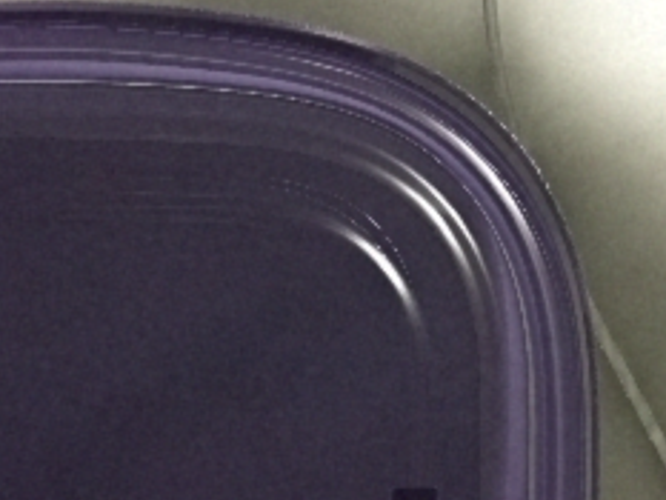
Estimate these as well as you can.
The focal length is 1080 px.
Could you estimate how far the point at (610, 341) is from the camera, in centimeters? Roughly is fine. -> roughly 23 centimeters
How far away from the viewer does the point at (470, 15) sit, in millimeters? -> roughly 222 millimeters
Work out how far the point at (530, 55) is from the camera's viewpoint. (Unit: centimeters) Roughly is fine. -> roughly 22 centimeters
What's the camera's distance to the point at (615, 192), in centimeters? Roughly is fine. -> roughly 23 centimeters
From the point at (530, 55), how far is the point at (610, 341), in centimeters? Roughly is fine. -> roughly 6 centimeters
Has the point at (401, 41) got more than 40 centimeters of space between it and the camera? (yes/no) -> no
